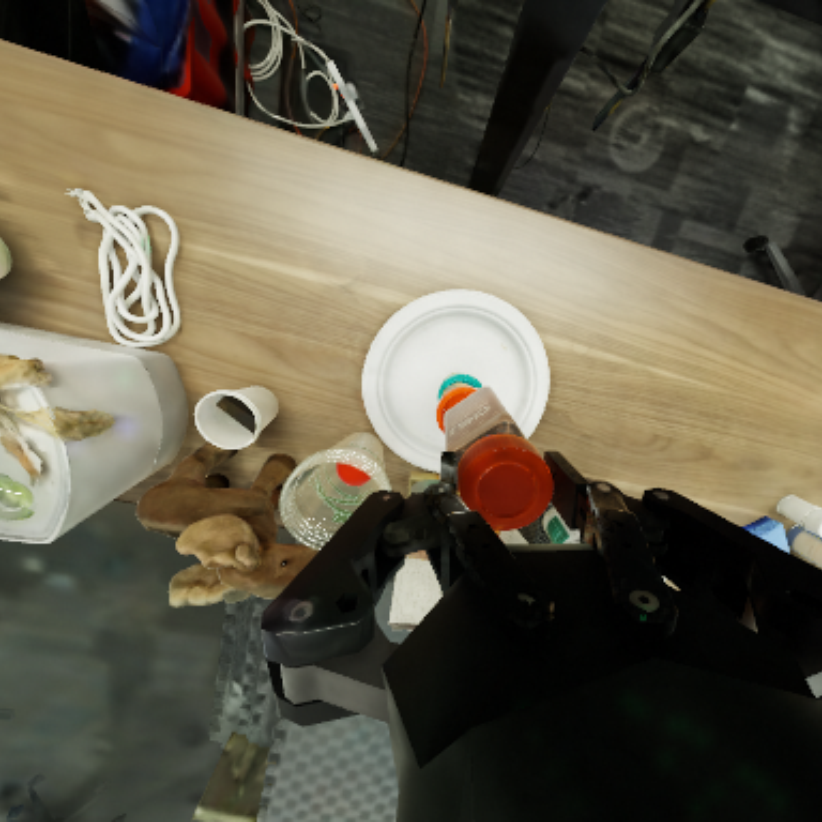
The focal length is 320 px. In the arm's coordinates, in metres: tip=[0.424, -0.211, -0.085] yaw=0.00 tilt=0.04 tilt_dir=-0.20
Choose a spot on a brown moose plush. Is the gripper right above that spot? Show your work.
Brown moose plush: pixel (242, 525)
Spot straight below the gripper: (495, 461)
Gap right in the picture ≈ -0.196 m
Gap up in the picture ≈ -0.096 m
Picture right, in the arm's axes = (cos(yaw), sin(yaw)) = (cos(0.00), sin(0.00)) = (1.000, 0.000)
Picture up, in the arm's axes = (-sin(yaw), cos(yaw)) = (0.000, 1.000)
Move = gap right × picture right + gap up × picture up = -0.196 × (1.000, 0.000) + (-0.096) × (0.000, 1.000) = (-0.196, -0.096) m
Target = tip + move = (0.424, -0.211) + (-0.196, -0.096) = (0.228, -0.307) m
Distance to move = √((-0.196)² + (-0.096)²) = 0.218 m
Lined up (within 0.02 m)? 0.218 ≥ 0.02, so no
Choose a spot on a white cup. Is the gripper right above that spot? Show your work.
White cup: pixel (227, 433)
Spot straight below the gripper: (495, 461)
Gap right in the picture ≈ -0.256 m
Gap up in the picture ≈ -0.047 m (as if seen from straight overhead; perspective puts the point's pixel above the landing spot)
Picture right, in the arm's axes = (cos(yaw), sin(yaw)) = (cos(0.00), sin(0.00)) = (1.000, 0.000)
Picture up, in the arm's axes = (-sin(yaw), cos(yaw)) = (0.000, 1.000)
Move = gap right × picture right + gap up × picture up = -0.256 × (1.000, 0.000) + (-0.047) × (0.000, 1.000) = (-0.256, -0.047) m
Target = tip + move = (0.424, -0.211) + (-0.256, -0.047) = (0.168, -0.258) m
Distance to move = √((-0.256)² + (-0.047)²) = 0.260 m
Lined up (within 0.02 m)? 0.260 ≥ 0.02, so no
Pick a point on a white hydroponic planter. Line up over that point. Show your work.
White hydroponic planter: pixel (163, 418)
Spot straight below the gripper: (495, 461)
Gap right in the picture ≈ -0.320 m
Gap up in the picture ≈ -0.029 m (as if seen from straight overhead; perspective puts the point's pixel above the landing spot)
Picture right, in the arm's axes = (cos(yaw), sin(yaw)) = (cos(0.00), sin(0.00)) = (1.000, 0.000)
Picture up, in the arm's axes = (-sin(yaw), cos(yaw)) = (0.000, 1.000)
Move = gap right × picture right + gap up × picture up = -0.320 × (1.000, 0.000) + (-0.029) × (0.000, 1.000) = (-0.320, -0.029) m
Target = tip + move = (0.424, -0.211) + (-0.320, -0.029) = (0.104, -0.240) m
Distance to move = √((-0.320)² + (-0.029)²) = 0.321 m
Lined up before moving (within 0.02 m)? 0.321 ≥ 0.02, so no
